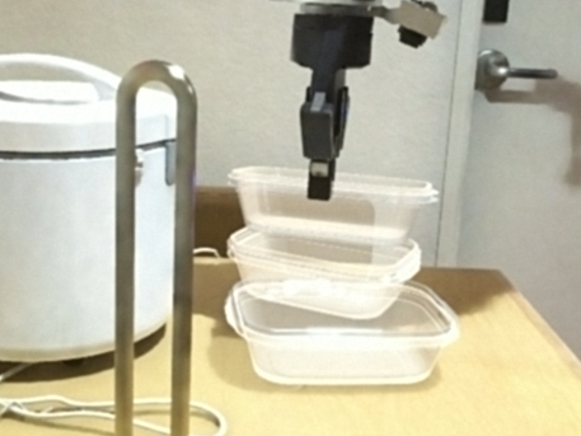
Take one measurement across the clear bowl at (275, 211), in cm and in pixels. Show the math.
Physical size ≈ 17.3 cm
Edge pixels: (240, 206), (415, 222)
Size in the image = √((415 − 240)² + (222 − 206)²) = 176 px
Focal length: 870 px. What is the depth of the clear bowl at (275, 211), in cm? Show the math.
Distance = focal length × physical size / size in the image = 870 × 17.3 / 176 = 85.5 cm
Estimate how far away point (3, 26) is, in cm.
184.6
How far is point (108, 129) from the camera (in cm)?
73.1
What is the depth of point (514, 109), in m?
1.99
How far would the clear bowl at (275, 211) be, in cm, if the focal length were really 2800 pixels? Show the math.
Distance = focal length × physical size / size in the image = 2800 × 17.3 / 176 = 275.2 cm
